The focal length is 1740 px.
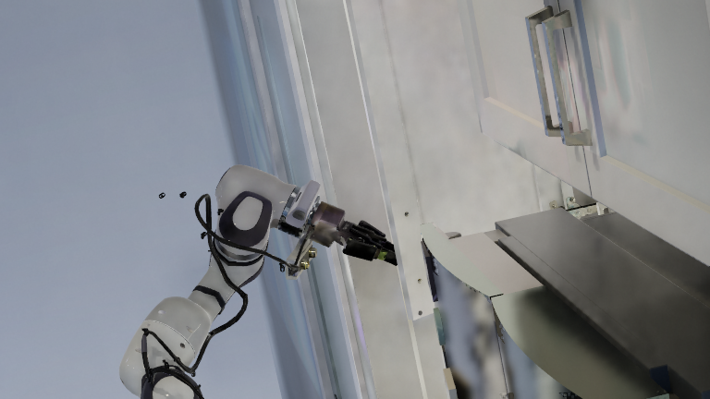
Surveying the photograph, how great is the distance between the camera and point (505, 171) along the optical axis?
10.681 ft

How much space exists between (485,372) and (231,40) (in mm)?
2952

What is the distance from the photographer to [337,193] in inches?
130.80

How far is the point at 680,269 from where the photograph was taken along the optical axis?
215.7cm

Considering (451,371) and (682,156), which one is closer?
(682,156)

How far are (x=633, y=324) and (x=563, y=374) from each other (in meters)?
0.193

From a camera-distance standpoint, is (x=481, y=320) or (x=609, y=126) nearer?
(x=609, y=126)

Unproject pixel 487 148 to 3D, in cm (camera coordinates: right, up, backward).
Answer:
(24.6, 9.5, -322.9)

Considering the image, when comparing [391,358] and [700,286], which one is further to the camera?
[391,358]

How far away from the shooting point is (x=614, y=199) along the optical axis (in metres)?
1.870

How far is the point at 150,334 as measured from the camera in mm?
2978

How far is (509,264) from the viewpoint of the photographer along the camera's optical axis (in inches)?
85.36

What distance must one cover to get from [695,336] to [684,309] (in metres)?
0.099

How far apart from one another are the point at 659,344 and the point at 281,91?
2337mm

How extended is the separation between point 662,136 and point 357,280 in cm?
171.1

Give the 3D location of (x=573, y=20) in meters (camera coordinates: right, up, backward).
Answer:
(0.234, 0.192, -1.865)

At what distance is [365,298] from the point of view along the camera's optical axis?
3370 millimetres

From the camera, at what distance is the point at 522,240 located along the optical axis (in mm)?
2331

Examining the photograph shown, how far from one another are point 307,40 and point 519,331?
1469 mm

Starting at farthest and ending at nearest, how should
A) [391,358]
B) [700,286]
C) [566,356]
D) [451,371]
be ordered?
[391,358] > [451,371] > [700,286] > [566,356]

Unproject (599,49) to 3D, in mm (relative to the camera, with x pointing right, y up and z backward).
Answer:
(256, 158, -1825)

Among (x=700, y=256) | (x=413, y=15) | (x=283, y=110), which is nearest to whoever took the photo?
(x=700, y=256)

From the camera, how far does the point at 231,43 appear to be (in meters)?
4.986
